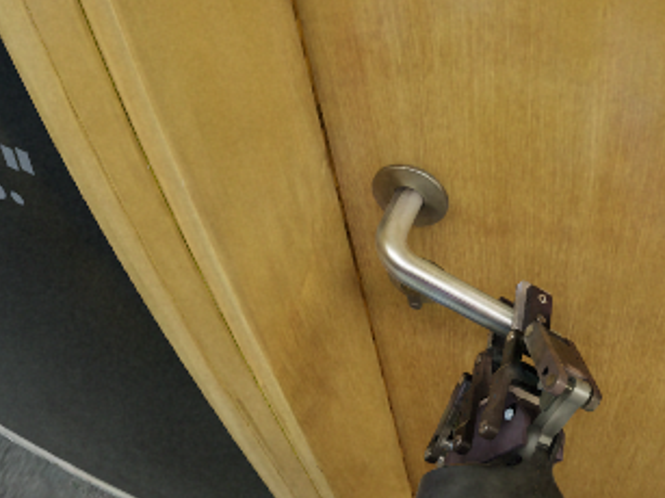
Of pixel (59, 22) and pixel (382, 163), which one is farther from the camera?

pixel (382, 163)

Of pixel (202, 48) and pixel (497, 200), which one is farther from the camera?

pixel (497, 200)

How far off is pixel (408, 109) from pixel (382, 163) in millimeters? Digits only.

48

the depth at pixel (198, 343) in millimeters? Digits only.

406

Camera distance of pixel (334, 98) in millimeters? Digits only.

374

